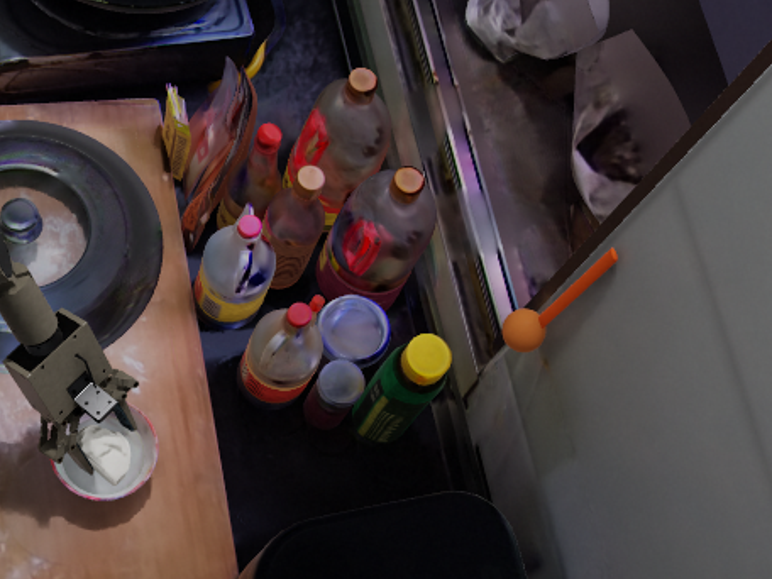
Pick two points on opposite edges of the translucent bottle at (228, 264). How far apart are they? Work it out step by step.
Real span ≈ 8.4 cm
Opposite edges: (203, 255), (272, 279)
Span in the image = √((272 - 203)² + (279 - 255)²) = 73 px
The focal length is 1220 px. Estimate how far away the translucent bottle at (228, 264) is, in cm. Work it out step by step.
Depth = focal length × real span / span in the image = 1220 × 8.4 / 73 = 140.4 cm
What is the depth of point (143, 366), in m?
1.47
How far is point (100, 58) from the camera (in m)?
1.54
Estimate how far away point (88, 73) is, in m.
1.56
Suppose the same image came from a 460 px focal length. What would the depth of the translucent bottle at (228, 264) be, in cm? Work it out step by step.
Depth = focal length × real span / span in the image = 460 × 8.4 / 73 = 52.9 cm
